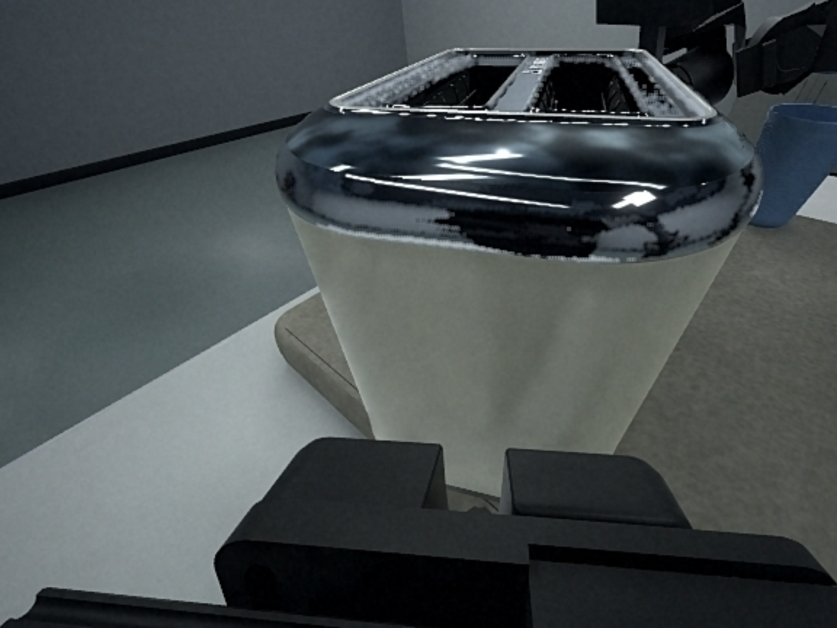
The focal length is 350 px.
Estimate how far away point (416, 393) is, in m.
0.132
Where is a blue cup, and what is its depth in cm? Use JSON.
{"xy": [791, 163], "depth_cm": 34.5}
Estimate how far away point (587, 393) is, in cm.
11.1
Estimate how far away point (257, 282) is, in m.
1.679
